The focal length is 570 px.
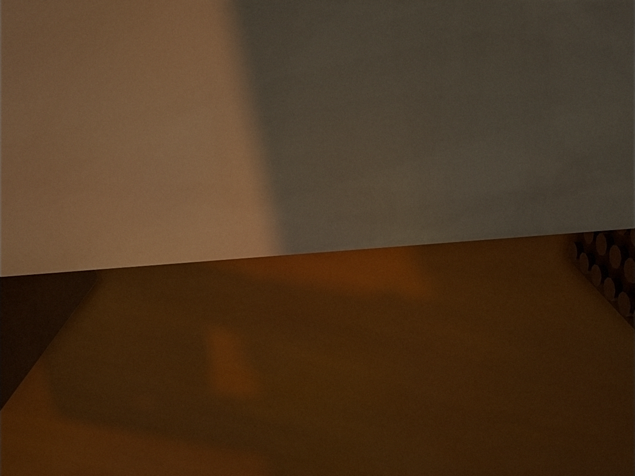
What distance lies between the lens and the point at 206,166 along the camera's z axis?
0.091 feet

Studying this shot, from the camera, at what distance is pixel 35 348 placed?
2.83 inches

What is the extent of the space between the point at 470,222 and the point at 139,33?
0.060ft

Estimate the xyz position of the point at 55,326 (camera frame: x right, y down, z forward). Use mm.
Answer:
(-35, 12, 77)

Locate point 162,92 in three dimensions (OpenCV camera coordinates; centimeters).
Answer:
(-0.7, -0.7, 2.6)

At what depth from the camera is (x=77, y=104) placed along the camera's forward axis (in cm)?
2.6

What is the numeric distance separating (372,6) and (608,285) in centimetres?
6.6

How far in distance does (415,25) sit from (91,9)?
0.014 metres

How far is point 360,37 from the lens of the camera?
26 millimetres

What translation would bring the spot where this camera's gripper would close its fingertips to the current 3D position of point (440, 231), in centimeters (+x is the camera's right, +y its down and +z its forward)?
(0.5, 0.9, -6.9)

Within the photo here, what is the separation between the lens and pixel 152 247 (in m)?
0.029

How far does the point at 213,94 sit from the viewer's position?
0.086 ft

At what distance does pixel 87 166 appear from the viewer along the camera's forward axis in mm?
27

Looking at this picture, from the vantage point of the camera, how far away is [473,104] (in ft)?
0.090

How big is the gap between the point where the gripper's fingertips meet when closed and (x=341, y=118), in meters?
0.072

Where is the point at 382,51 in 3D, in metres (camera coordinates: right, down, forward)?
(0.003, -0.008, 0.026)

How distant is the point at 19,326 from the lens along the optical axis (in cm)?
6.8
